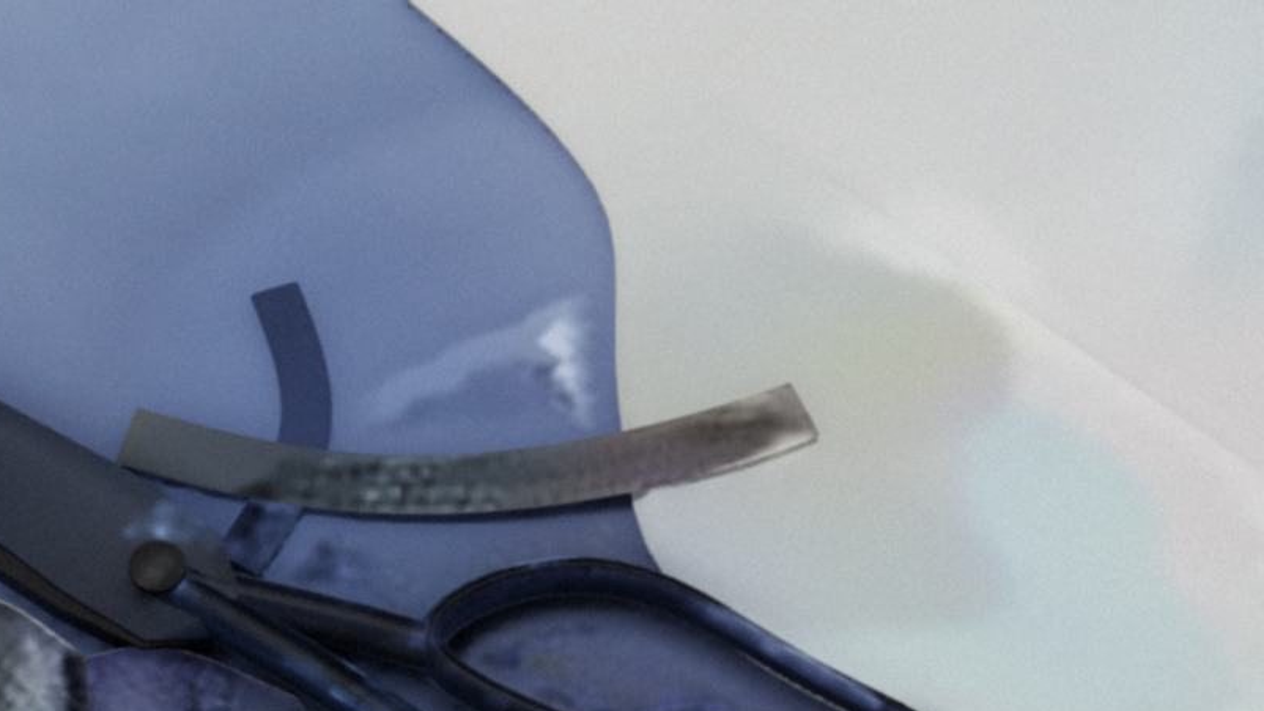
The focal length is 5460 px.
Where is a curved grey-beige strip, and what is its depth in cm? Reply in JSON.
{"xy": [504, 469], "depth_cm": 95.6}
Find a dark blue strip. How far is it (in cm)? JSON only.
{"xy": [315, 409], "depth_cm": 96.3}
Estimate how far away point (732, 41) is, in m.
1.003
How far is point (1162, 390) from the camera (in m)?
0.968
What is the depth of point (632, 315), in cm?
97.3
